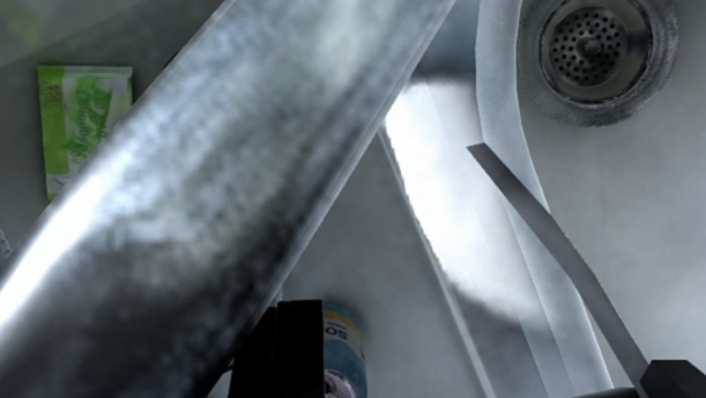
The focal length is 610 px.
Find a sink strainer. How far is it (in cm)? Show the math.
Position in the image: (616, 43)
Opposite edges: (538, 46), (651, 46)
Size in pixels = 651 − 538 = 113 px
Actual size ≈ 8.1 cm
Distance from the camera = focal length × actual size / size in pixels = 610 × 8.1 / 113 = 43.7 cm
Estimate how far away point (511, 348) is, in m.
0.269
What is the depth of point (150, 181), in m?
0.067
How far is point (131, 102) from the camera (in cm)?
49.5
